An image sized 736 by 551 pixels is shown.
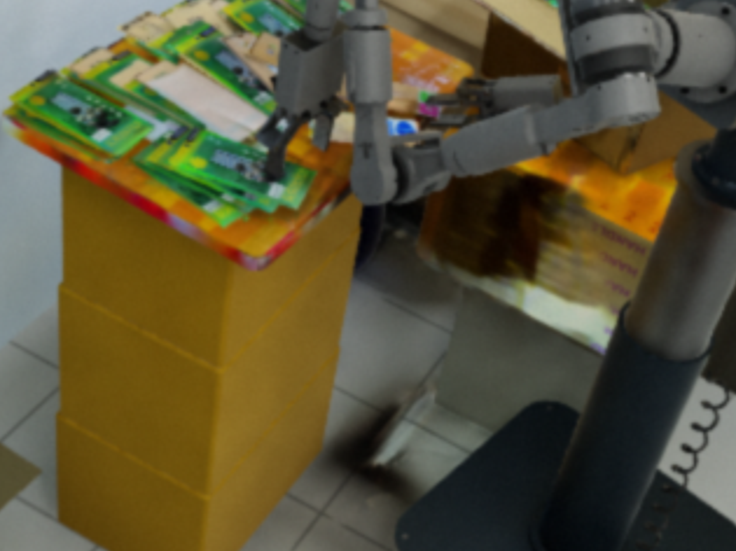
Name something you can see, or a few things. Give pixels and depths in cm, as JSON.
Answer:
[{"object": "green package", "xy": [213, 22], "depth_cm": 214.3}]

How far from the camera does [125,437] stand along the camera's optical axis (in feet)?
7.79

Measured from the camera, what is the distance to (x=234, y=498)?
8.159 feet

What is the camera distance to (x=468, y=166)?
1.59 m

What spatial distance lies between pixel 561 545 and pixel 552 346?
19.04 inches

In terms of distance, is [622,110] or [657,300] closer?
[622,110]

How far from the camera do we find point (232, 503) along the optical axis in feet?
8.16

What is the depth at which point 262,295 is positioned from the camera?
2.14 m

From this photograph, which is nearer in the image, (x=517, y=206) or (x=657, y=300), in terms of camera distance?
(x=657, y=300)

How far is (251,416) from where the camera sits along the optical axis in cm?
236.1

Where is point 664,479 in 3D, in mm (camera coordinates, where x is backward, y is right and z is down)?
(-2625, 581, 400)

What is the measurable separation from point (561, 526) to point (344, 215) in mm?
668

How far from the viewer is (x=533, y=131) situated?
1.51 m

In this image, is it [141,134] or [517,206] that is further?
[517,206]

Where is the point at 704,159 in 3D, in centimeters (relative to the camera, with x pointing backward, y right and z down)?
(-188.6, 47.3, -16.3)

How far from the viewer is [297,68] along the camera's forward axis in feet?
5.44

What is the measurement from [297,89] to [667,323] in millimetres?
699

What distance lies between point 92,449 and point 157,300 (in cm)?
46.6
